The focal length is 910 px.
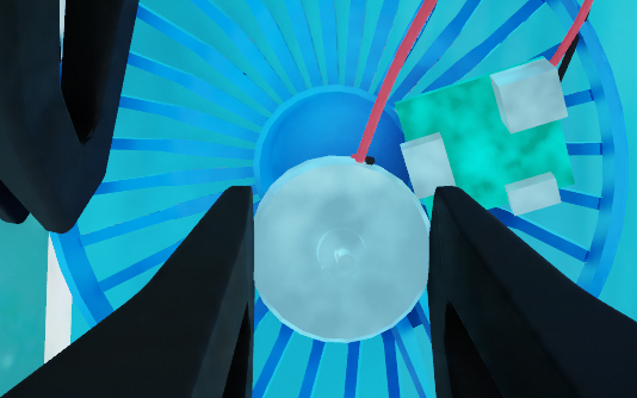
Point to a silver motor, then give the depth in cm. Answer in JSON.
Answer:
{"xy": [360, 267], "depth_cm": 11.5}

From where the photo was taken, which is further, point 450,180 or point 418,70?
point 418,70

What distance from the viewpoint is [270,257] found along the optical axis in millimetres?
116

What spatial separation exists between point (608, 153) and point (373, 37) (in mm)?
48

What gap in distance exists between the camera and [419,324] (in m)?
0.163

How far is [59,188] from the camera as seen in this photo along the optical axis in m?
0.123

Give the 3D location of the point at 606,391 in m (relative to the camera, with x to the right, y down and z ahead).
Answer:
(0.020, 0.013, 0.063)

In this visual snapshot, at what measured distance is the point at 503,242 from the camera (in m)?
0.091

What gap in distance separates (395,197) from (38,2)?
2.01 inches

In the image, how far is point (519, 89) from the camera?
0.124m

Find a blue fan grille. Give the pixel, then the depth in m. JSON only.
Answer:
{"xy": [335, 126], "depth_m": 0.163}

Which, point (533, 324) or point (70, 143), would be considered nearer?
point (533, 324)

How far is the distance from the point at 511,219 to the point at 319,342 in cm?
4.0

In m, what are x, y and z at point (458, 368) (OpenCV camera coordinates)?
(0.016, 0.019, 0.103)

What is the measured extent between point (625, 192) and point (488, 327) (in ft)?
0.175

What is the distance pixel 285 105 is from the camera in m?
0.152

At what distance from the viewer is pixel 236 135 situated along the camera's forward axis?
16.4 centimetres

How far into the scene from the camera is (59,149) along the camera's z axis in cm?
11.8

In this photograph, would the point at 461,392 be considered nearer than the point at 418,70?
Yes
